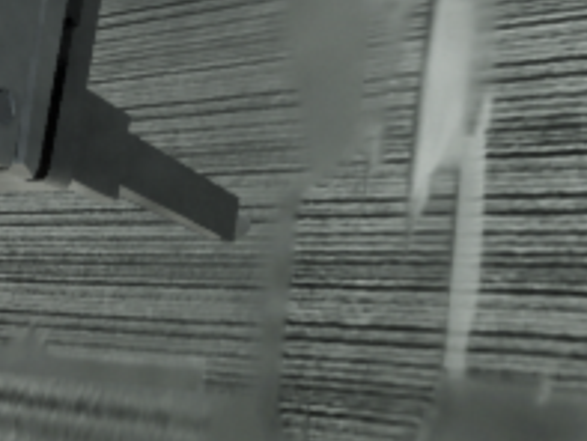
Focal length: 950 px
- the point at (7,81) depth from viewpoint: 0.140 m
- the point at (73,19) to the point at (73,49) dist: 0.007 m
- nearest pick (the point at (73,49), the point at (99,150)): the point at (73,49)
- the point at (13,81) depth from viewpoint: 0.141 m
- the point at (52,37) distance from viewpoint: 0.149 m
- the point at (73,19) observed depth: 0.156 m
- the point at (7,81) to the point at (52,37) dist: 0.013 m
